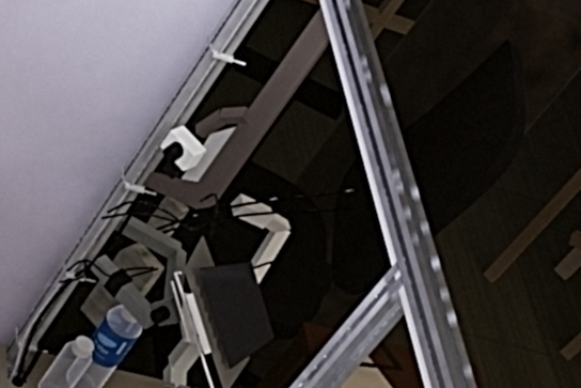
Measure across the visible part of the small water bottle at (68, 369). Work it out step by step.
Physical size ≈ 4.8 cm
Edge pixels: (54, 360), (79, 377)
Apparent size = √((79 - 54)² + (377 - 360)²) = 30 px
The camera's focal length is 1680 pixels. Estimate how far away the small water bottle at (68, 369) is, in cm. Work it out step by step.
Depth = focal length × physical size / apparent size = 1680 × 4.8 / 30 = 268.8 cm
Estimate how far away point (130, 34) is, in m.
2.273
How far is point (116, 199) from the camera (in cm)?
245.4
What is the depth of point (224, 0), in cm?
224.9
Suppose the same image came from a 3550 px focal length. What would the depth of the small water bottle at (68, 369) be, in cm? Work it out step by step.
Depth = focal length × physical size / apparent size = 3550 × 4.8 / 30 = 568.0 cm
